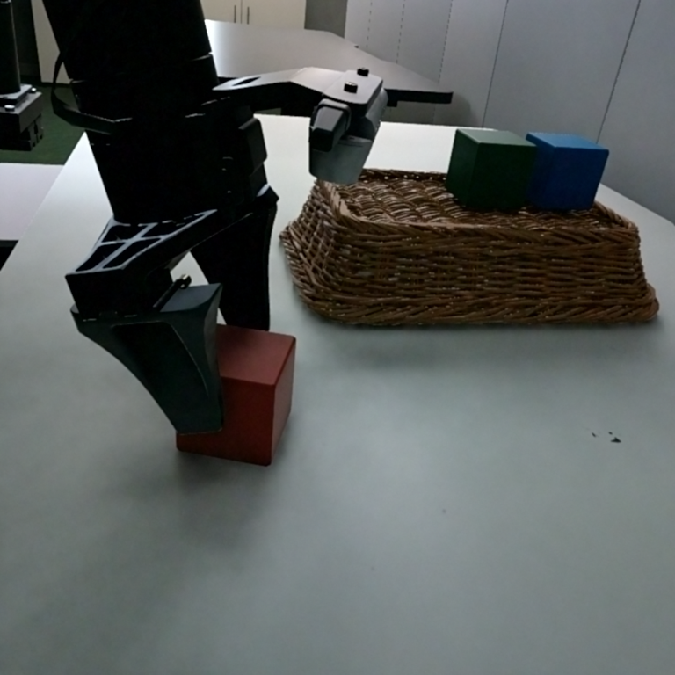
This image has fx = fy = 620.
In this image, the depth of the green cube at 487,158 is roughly 47 cm.
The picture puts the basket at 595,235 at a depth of 48 cm.
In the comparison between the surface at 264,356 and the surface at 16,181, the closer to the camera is the surface at 264,356.
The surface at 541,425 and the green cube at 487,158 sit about 21 cm from each other.
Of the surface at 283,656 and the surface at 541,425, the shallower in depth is the surface at 283,656.
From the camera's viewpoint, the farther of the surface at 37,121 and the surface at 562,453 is the surface at 37,121.
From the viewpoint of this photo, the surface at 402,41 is 192 cm away.
